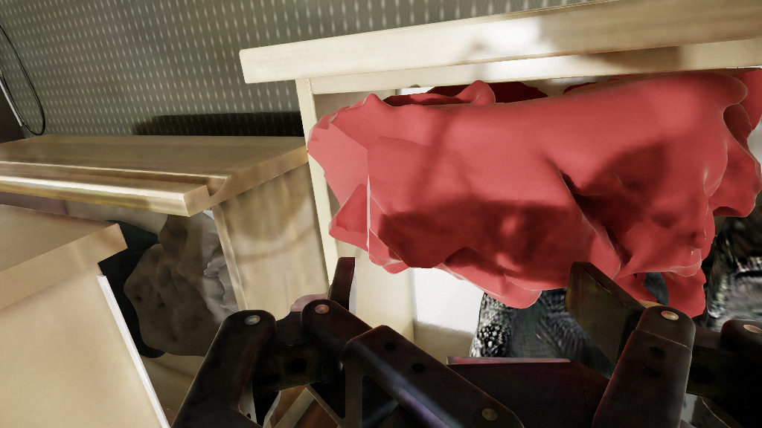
Prompt: Side offset from my fingertips to the spot at 234,177? Tell me briefly.
Response: About 6.3 inches to the left, I think.

Prompt: Looking at this wrist-camera photo, should the end effector go up or down to be pointed right at the spot at 419,328? Tell me briefly.
Response: It has to go down to point at the spot at 419,328.

Prompt: How far is the spot at 260,221 from the end effector fingertips? Tell me briefly.
Response: Looks like 10.2 inches.

Prompt: Estimate how far from the lens the spot at 419,328 is. Tell me briefly.
Response: That's 18.7 inches.

Prompt: Please estimate how far the spot at 234,177 lies ahead of the gripper tips along its pointing axis. Tell me briefly.
Response: 6.8 inches from the fingertips.

